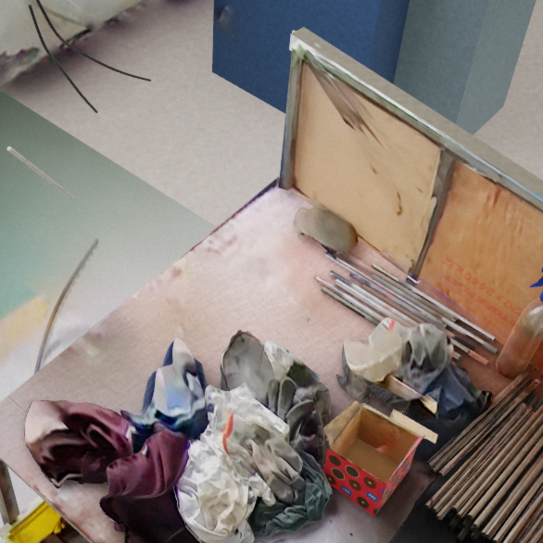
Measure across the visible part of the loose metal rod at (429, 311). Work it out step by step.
Actual size ~ 34.8 cm
Edges: (372, 276), (497, 352)
Size in the image = sqrt((497 - 372)**2 + (352 - 276)**2) = 146 px
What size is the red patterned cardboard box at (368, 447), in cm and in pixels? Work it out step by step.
Actual size ~ 19.9 cm
Edges: (335, 488), (398, 412)
Size in the image = sqrt((398 - 335)**2 + (488 - 412)**2) = 99 px
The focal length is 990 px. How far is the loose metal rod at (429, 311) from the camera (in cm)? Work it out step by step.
Distance from the camera = focal length * actual size / size in the image = 990 * 34.8 / 146 = 236.0 cm
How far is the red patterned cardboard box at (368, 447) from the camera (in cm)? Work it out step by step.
Distance from the camera = focal length * actual size / size in the image = 990 * 19.9 / 99 = 199.0 cm
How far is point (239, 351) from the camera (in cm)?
205.2
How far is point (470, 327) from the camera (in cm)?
230.5
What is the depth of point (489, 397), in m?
2.138
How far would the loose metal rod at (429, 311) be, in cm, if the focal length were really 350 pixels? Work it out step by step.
Distance from the camera = focal length * actual size / size in the image = 350 * 34.8 / 146 = 83.4 cm
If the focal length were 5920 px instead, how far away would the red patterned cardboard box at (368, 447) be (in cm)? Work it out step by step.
Distance from the camera = focal length * actual size / size in the image = 5920 * 19.9 / 99 = 1190.0 cm
